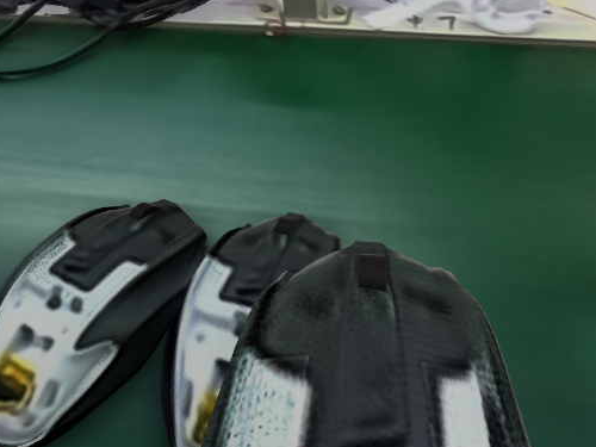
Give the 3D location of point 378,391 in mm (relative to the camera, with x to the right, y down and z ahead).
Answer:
(16, 31, 75)

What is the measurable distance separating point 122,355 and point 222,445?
115 millimetres

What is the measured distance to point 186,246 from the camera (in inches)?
7.95

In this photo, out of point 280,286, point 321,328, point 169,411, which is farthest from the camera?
point 169,411

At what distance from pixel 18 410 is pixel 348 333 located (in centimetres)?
15.6

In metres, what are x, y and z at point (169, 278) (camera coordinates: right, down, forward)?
(-0.059, 0.024, 0.195)

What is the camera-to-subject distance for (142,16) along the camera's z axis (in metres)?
0.391

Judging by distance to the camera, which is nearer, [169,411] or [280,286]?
[280,286]

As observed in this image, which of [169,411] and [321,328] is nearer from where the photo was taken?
[321,328]

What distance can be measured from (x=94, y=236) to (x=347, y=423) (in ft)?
0.524

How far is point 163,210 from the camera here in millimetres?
215

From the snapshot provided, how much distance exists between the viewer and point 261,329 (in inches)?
3.79

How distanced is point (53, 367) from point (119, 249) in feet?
0.164

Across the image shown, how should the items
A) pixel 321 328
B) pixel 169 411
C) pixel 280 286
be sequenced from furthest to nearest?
pixel 169 411 → pixel 280 286 → pixel 321 328

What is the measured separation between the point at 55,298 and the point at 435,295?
15.8 cm

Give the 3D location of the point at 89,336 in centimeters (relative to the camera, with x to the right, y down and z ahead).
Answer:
(-8.3, 4.3, 17.4)

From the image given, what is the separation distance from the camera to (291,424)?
0.078 meters

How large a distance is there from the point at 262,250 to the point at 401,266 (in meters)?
0.080

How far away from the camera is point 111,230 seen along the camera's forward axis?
0.194 meters

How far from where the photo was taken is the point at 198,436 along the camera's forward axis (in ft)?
0.518

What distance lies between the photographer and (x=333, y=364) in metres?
0.083

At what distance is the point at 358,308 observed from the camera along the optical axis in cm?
8.9
